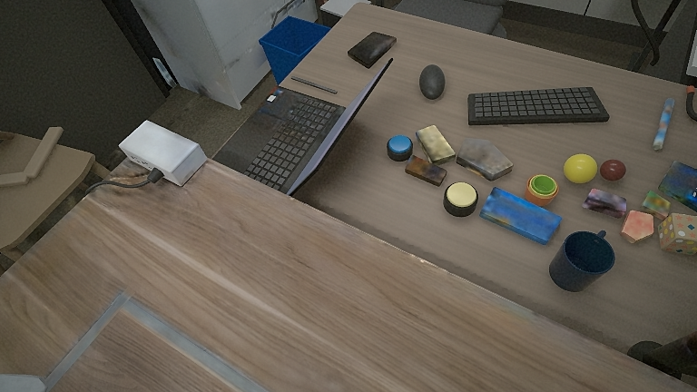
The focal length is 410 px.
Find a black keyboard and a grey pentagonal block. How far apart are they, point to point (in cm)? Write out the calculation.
Black keyboard: pixel (564, 105), depth ≈ 90.7 cm
Grey pentagonal block: pixel (481, 160), depth ≈ 84.8 cm
Gap across the image ≈ 24.2 cm
Depth gap = 90.7 - 84.8 = 5.9 cm
Straight-line distance = √(gap across the image² + depth gap²) = √(24.2² + 5.9²) = 24.9 cm
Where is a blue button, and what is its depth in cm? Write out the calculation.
Location: (400, 143)
Edge pixels: (386, 148), (412, 148)
Apparent span = 412 - 386 = 26 px
True span ≈ 5.7 cm
Depth = focal length × true span / apparent span = 410 × 5.7 / 26 = 89.9 cm
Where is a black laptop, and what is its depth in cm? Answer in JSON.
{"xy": [277, 131], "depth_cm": 97.2}
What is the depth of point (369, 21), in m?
1.194
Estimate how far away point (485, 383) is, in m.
0.501
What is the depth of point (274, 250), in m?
0.635
